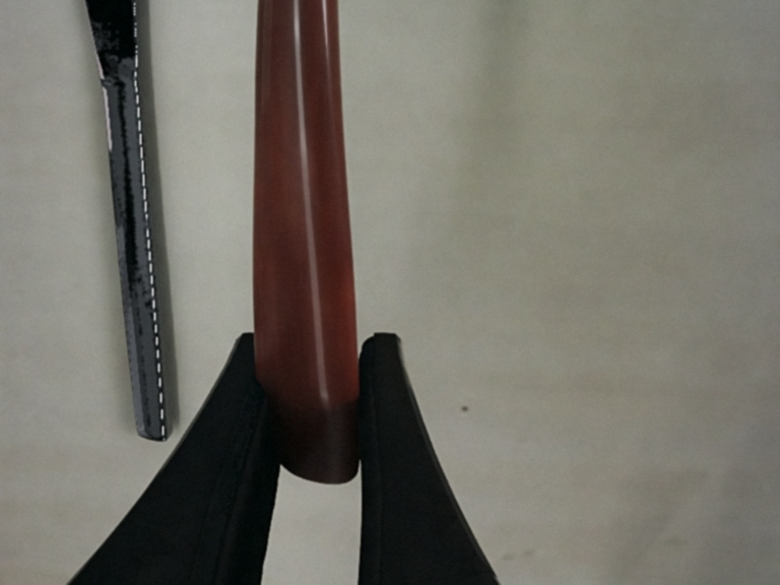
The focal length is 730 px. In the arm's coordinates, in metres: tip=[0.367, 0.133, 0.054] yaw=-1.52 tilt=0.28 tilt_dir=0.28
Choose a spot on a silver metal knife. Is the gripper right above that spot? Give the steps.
Silver metal knife: pixel (145, 322)
Spot straight below the gripper: (365, 215)
Offset right in the image ≈ -0.061 m
Offset up in the image ≈ -0.031 m
Image right, in the arm's axes = (cos(yaw), sin(yaw)) = (cos(-1.52), sin(-1.52)) = (0.051, -0.999)
Image up, in the arm's axes = (-sin(yaw), cos(yaw)) = (0.999, 0.051)
Move = offset right × image right + offset up × image up = -0.061 × (0.051, -0.999) + (-0.031) × (0.999, 0.051) = (-0.034, 0.059) m
New position = tip + move = (0.367, 0.133) + (-0.034, 0.059) = (0.333, 0.192) m
Length of the move = √((-0.034)² + 0.059²) = 0.068 m
Lined up (within 0.02 m)? 0.068 ≥ 0.02, so no
